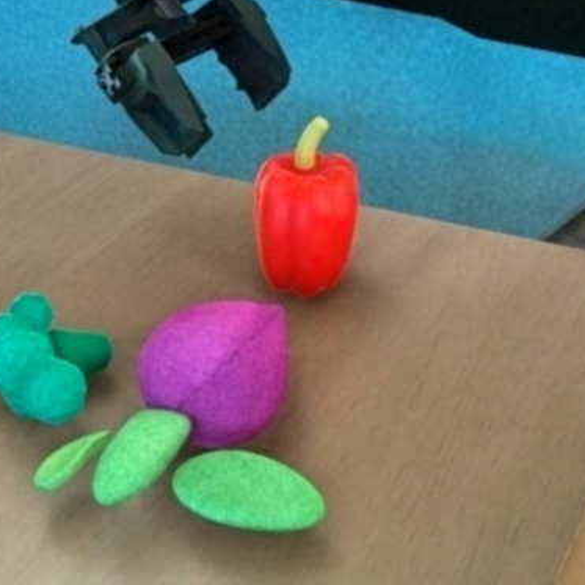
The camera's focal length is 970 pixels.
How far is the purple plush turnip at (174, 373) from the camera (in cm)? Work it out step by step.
Real size ≈ 4.6 cm
Edge pixels: (154, 331), (212, 448)
Apparent size = √((212 - 154)² + (448 - 331)²) = 131 px
Distance from the camera = focal length · real size / apparent size = 970 · 4.6 / 131 = 34.1 cm
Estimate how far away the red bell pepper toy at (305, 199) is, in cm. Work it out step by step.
Real size ≈ 7.2 cm
Edge pixels: (305, 128), (305, 296)
Apparent size = 296 - 128 = 168 px
Distance from the camera = focal length · real size / apparent size = 970 · 7.2 / 168 = 41.6 cm
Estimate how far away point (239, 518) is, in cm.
29.6
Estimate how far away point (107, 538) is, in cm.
31.6
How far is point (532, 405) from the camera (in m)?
0.353
